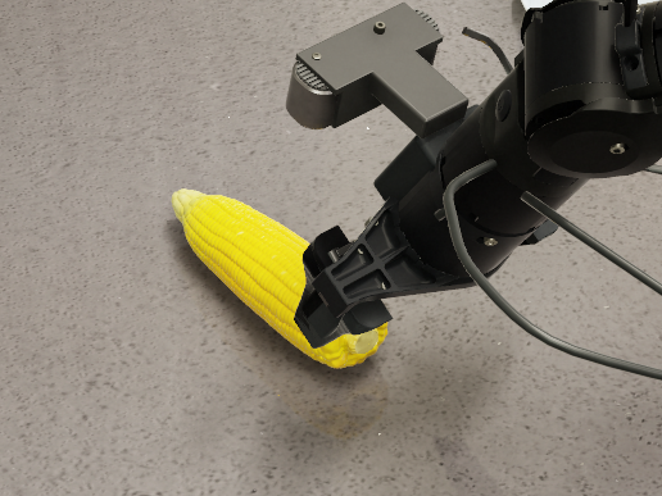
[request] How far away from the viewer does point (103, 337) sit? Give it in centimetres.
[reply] 139 centimeters.
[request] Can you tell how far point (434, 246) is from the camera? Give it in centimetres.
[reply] 121 centimeters.
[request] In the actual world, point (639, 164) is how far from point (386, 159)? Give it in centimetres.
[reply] 40 centimeters.
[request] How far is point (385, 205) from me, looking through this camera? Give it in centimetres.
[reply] 123 centimeters.
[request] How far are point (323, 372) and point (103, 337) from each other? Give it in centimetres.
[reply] 12 centimeters.
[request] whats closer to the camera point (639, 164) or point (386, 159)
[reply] Point (639, 164).
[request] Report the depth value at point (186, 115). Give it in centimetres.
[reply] 155 centimeters.
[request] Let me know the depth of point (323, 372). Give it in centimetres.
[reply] 136 centimeters.
